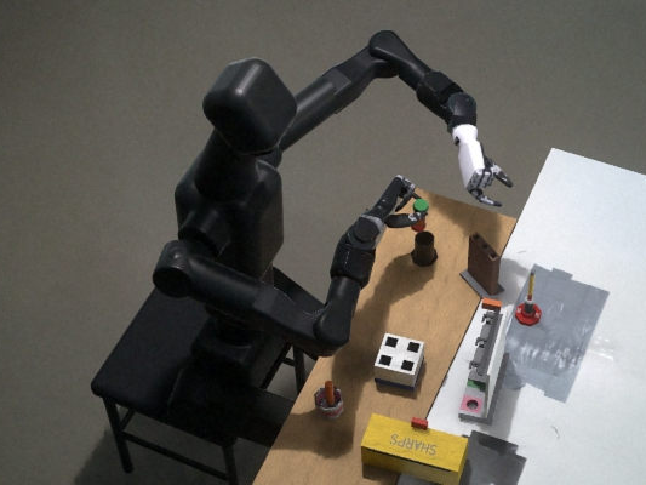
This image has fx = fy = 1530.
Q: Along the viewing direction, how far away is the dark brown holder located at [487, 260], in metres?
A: 3.44 m
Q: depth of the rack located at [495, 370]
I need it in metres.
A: 3.27 m
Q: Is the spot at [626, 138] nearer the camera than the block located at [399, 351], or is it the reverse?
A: the block located at [399, 351]
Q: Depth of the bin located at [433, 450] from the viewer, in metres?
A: 3.20 m
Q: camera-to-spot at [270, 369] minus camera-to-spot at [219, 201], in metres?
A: 0.61 m
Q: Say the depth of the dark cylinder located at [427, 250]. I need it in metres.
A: 3.55 m
